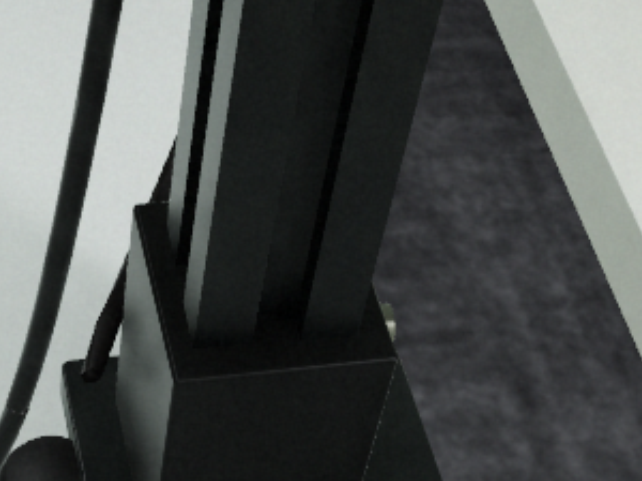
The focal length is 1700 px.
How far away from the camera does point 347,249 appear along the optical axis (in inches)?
11.29

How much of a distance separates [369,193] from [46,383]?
125 millimetres

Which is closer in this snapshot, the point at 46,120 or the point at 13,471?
the point at 13,471

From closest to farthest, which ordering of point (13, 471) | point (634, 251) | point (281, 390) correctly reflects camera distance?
point (281, 390), point (13, 471), point (634, 251)

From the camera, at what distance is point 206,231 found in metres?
0.279

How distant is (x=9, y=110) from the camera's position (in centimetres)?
43.1

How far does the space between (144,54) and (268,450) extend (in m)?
0.168

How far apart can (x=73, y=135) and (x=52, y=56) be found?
193 mm

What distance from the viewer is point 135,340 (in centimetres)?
32.9

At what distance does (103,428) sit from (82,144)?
0.368ft

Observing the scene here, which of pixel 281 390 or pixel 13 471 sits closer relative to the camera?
pixel 281 390

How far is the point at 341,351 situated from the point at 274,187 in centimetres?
4.3

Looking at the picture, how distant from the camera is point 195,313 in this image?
0.293m

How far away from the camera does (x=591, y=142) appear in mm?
436

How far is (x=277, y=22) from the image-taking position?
0.246 meters

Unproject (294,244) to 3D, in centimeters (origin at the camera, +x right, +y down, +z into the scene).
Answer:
(-0.5, 0.1, 29.1)

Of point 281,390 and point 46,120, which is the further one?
point 46,120

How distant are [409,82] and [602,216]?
18.3cm

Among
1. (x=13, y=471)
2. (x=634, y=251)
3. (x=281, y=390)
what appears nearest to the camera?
(x=281, y=390)

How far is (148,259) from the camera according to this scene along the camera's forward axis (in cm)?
31.1

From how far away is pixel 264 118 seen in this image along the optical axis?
0.851 feet

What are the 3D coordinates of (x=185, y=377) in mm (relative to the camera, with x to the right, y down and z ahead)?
(-23, 24, 294)

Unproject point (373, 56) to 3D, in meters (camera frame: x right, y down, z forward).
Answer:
(0.008, -0.028, 0.255)
